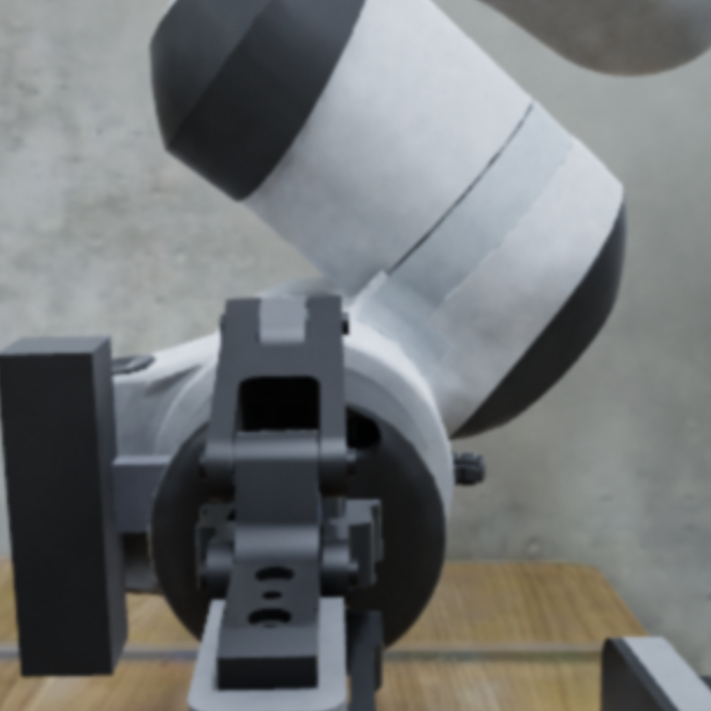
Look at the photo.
Q1. by how far is the surface at <133, 426> above or below the gripper axis in the wrist cam image
Answer in cm.
A1. up by 1.2

Q2. Give the lateral move that would center the gripper on the surface at <126, 496>. Answer in cm.
A2. left by 5.0

Q3. Does the direction the gripper faces take it within 2.4 centimetres of the surface at <398, 633>?
A3. no

Q4. how far is the surface at <133, 426> in front of gripper along the direction its pointing
Answer in cm.
A4. 17.9

Q5. is the surface at <133, 426> on the gripper's right side
A5. no

Q6. Along the line the hand is pointing, how far ahead of the fingertips does the surface at <126, 496> lie, in cm?
A6. 17.0

Q7. How far is the surface at <398, 633> from where the picture was taken, in cm?
A7. 28.7

